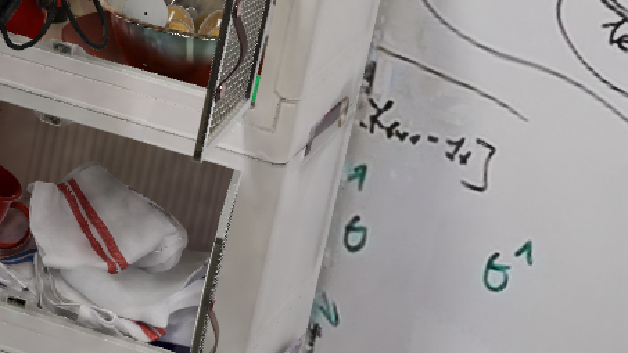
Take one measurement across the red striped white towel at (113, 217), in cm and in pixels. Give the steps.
True size ~ 14.7 cm
Edge pixels: (29, 217), (175, 217)
Size in the image = 175 - 29 = 146 px
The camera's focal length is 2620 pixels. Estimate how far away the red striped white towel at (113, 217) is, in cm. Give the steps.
Depth = focal length * true size / size in the image = 2620 * 14.7 / 146 = 263.8 cm
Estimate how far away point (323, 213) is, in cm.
270.8
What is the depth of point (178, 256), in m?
2.634
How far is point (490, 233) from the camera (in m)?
2.707
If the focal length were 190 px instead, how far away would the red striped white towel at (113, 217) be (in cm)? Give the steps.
Depth = focal length * true size / size in the image = 190 * 14.7 / 146 = 19.1 cm
